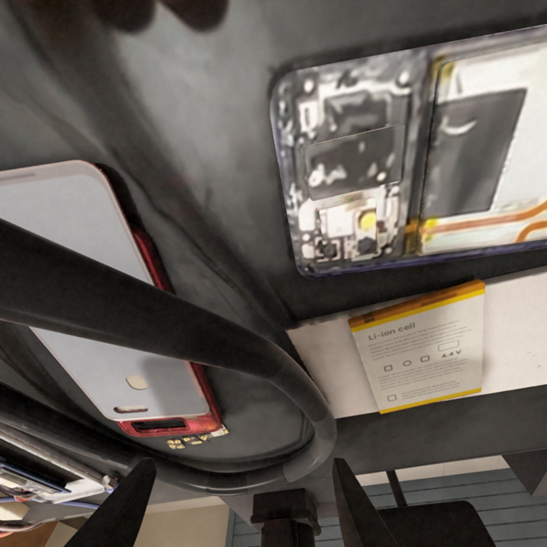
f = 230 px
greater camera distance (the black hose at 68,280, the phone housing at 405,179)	phone housing
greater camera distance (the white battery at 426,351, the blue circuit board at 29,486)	blue circuit board
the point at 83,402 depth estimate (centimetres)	16.7
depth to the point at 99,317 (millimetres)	45
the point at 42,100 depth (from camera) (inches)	3.1
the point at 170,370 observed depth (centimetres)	13.5
